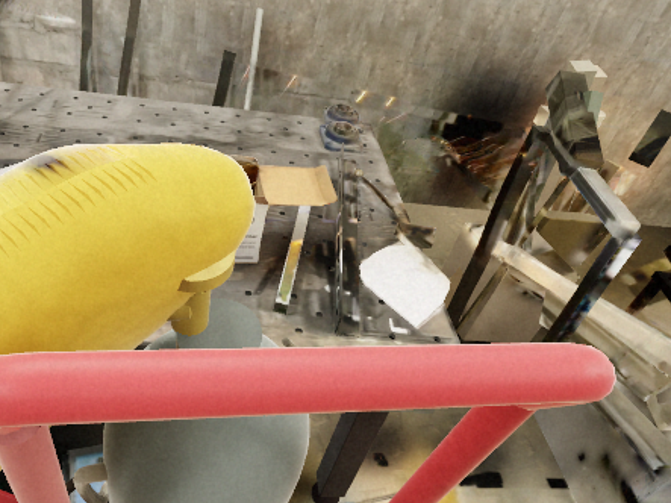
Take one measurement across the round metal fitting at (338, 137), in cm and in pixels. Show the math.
True span ≈ 11.9 cm
Endpoints: (319, 137), (358, 137)
Span in pixels = 358 − 319 = 39 px
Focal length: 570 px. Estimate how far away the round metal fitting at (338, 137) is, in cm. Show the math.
Distance from the camera = focal length × true span / span in pixels = 570 × 11.9 / 39 = 173.9 cm
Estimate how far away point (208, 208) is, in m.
0.351
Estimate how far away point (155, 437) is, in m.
0.467
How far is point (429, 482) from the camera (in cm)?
49.0
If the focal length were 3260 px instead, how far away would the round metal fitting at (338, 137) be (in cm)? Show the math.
Distance from the camera = focal length × true span / span in pixels = 3260 × 11.9 / 39 = 994.7 cm
